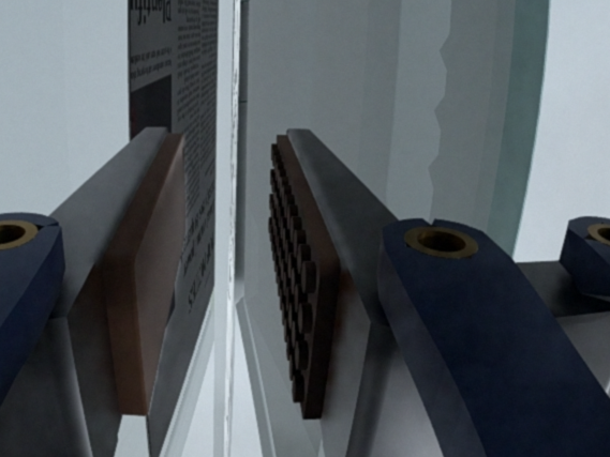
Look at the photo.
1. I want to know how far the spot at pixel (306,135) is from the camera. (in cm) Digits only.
9.3
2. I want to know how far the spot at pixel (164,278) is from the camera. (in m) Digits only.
0.069
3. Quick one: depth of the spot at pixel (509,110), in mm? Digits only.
136
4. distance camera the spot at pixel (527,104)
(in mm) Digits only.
129
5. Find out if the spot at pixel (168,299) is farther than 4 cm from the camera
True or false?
True
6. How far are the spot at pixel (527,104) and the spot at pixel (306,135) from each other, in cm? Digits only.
7.1
